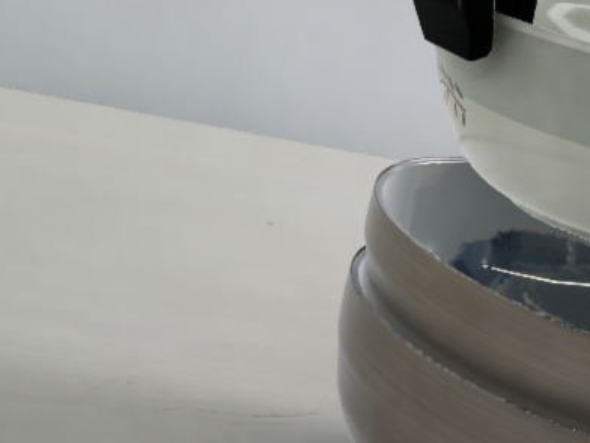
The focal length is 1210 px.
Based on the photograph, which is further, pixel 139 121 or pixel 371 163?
pixel 371 163

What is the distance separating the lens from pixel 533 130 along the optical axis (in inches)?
11.06

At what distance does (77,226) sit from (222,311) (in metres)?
0.08

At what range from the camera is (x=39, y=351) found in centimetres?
39.8

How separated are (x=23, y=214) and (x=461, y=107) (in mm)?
259

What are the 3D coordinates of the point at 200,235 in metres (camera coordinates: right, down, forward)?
(-0.042, 0.006, 0.540)

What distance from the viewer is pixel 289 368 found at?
434 mm

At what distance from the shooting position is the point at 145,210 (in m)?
0.55

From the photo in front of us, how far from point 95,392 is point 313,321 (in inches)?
4.76

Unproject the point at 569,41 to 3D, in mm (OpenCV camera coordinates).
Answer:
(60, -39, 261)

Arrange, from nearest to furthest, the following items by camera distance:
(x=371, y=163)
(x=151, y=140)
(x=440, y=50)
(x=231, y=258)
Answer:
(x=440, y=50) < (x=231, y=258) < (x=151, y=140) < (x=371, y=163)

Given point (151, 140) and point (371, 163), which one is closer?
point (151, 140)

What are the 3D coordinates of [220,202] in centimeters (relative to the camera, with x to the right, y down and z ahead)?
(-3.6, -0.9, 59.1)

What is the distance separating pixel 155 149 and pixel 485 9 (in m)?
0.40

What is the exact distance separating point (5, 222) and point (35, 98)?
198 millimetres

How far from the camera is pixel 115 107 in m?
0.70

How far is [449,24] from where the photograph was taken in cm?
27.5

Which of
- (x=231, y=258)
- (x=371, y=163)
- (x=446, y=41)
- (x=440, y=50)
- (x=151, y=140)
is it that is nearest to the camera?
(x=446, y=41)

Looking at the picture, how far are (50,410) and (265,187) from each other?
0.28 metres

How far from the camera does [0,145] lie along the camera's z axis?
58.7 cm

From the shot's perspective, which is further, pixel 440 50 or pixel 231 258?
pixel 231 258

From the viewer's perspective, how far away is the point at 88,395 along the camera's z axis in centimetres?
37.9

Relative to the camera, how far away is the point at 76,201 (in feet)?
1.77
